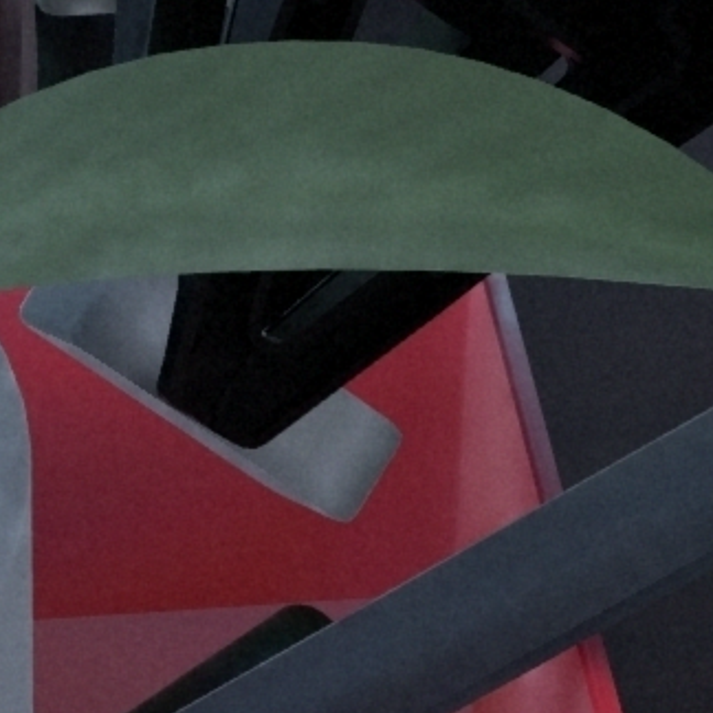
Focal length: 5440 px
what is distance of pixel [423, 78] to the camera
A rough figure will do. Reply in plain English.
28 centimeters.
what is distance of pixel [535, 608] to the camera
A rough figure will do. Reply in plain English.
58 centimeters.
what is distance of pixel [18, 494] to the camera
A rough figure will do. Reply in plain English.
42 centimeters.
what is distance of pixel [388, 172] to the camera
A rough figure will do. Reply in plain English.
27 centimeters.
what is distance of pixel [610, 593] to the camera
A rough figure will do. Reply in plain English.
58 centimeters.
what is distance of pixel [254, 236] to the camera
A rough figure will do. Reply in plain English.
27 centimeters.
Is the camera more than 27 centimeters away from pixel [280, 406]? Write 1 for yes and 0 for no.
1
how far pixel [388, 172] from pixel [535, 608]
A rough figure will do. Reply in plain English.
32 centimeters or so.
